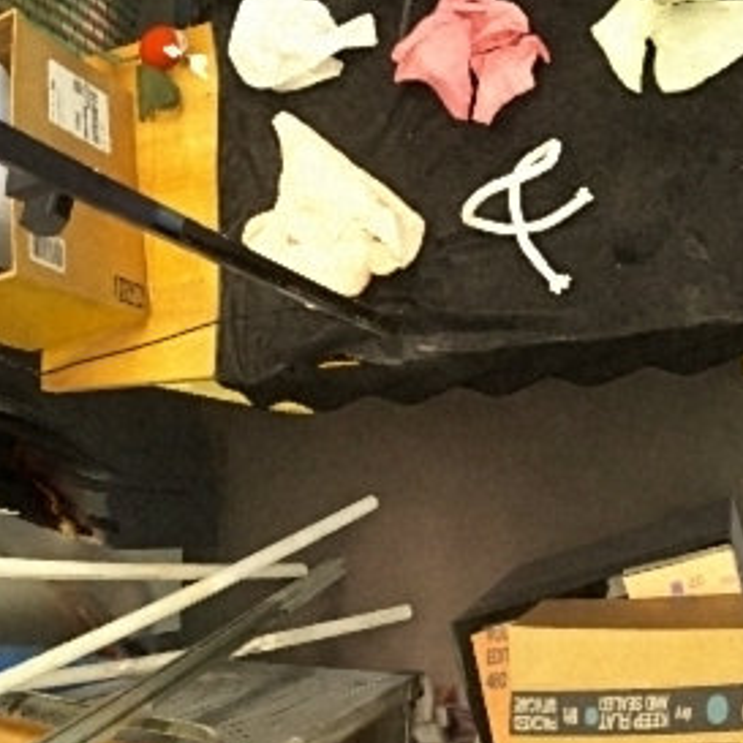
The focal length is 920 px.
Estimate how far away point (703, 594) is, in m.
1.308
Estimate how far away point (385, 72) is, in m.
1.338
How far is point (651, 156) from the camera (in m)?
1.186
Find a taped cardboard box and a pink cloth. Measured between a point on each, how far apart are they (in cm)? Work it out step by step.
Taped cardboard box: at (591, 681), depth: about 109.8 cm
Pink cloth: at (434, 50), depth: about 123.0 cm
Gap in the image plane: about 86.3 cm
Depth gap = 123.0 - 109.8 = 13.2 cm
Distance = sqrt(gap in the image plane^2 + depth gap^2) = sqrt(86.3^2 + 13.2^2) = 87.3 cm
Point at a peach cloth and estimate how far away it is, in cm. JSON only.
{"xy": [338, 210], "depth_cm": 125.0}
